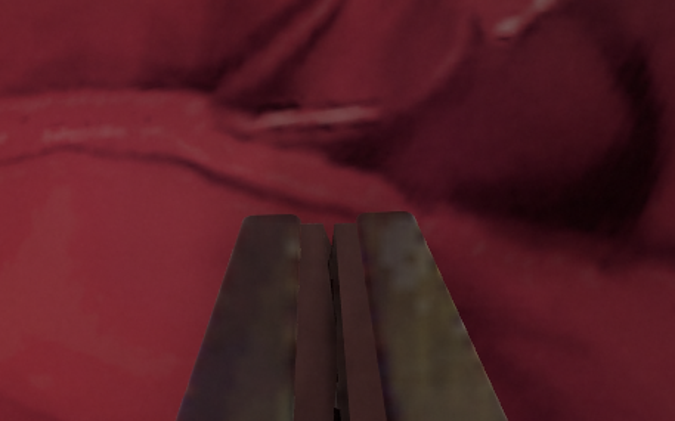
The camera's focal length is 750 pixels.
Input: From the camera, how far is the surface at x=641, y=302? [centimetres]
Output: The camera is 9.3 centimetres from the surface at x=641, y=302.
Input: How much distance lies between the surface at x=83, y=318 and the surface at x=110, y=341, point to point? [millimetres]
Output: Around 5 millimetres.
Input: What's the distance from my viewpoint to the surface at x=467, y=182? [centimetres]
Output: Roughly 9.8 centimetres.
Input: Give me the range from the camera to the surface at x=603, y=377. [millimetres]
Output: Close to 94 millimetres.
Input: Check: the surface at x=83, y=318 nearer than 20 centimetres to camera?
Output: yes
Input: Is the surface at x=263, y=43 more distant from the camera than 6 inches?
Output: no
